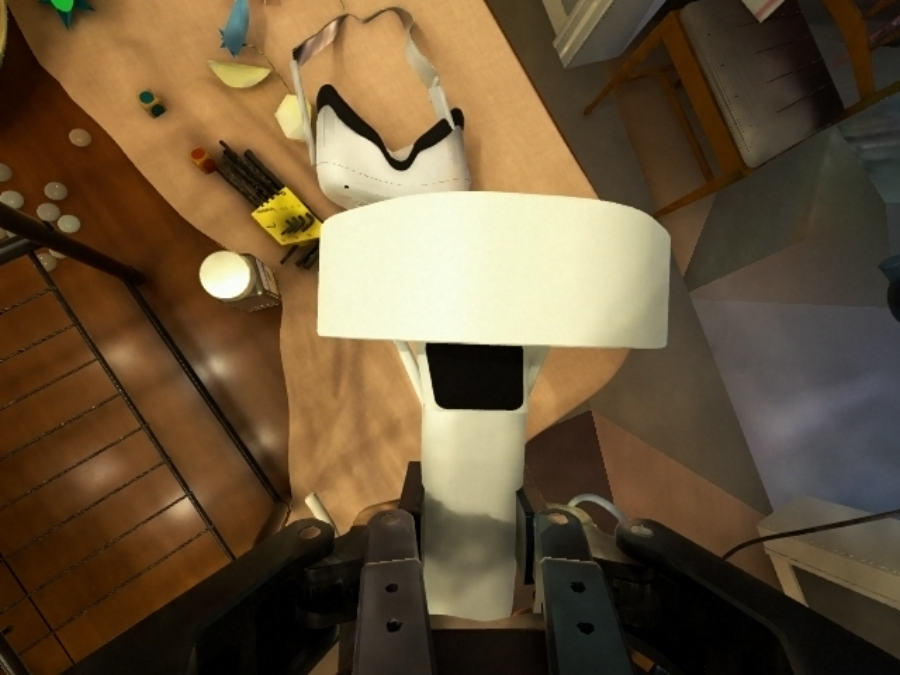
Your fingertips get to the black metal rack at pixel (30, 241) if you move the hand 0.308 m left, 0.107 m up and 0.158 m forward.
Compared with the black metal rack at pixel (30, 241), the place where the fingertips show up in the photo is lower.
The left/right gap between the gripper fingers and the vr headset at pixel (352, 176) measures 0.104 m left.
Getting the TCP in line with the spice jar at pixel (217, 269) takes 0.211 m left and 0.091 m up.
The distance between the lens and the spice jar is 0.362 m.
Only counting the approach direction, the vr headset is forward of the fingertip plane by 0.283 m.
